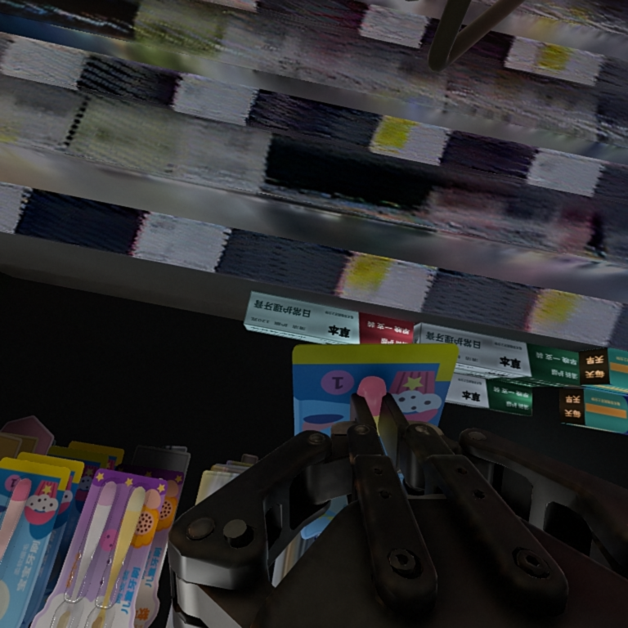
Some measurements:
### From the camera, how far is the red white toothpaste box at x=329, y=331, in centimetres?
40.4

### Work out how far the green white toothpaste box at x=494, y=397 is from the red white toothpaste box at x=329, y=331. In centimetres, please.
29.7

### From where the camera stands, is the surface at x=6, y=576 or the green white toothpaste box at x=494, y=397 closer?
surface at x=6, y=576

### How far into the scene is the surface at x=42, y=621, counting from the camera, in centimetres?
32.1

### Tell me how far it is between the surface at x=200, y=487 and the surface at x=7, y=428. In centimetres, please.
34.1

